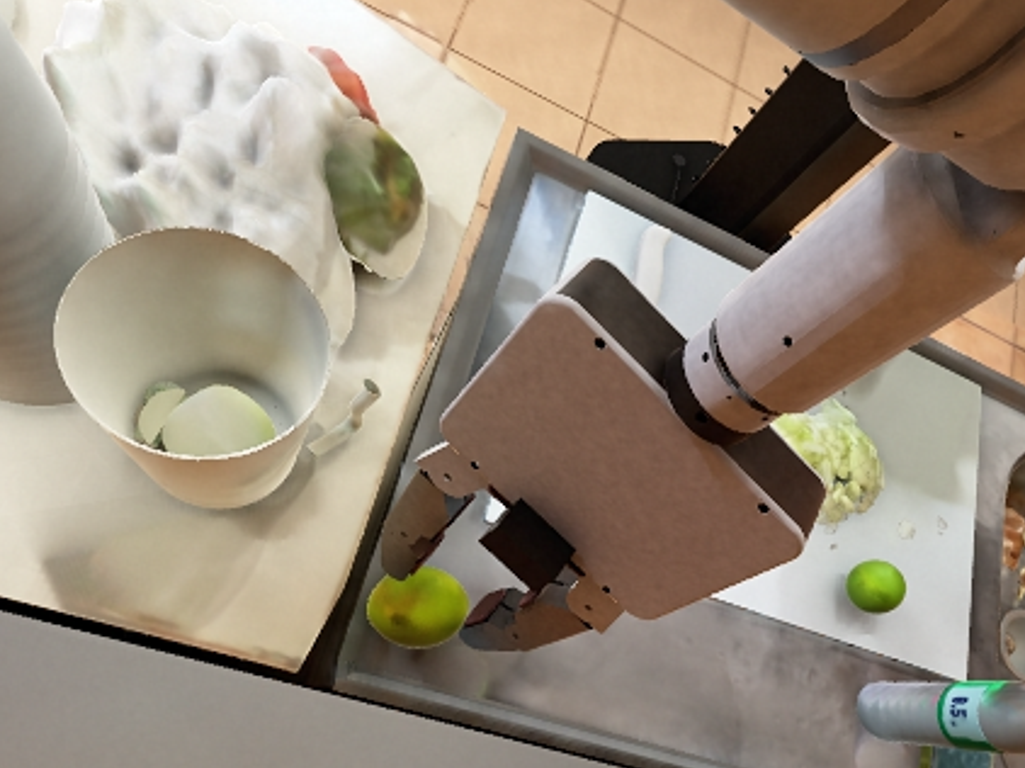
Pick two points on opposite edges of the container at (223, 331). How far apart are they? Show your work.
Real span ≈ 13.3 cm
Edge pixels: (114, 441), (291, 264)
Span in pixels = √((291 - 114)² + (441 - 264)²) = 250 px
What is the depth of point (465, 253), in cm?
164.8
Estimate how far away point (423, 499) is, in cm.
43.9
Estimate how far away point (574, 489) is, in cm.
36.7
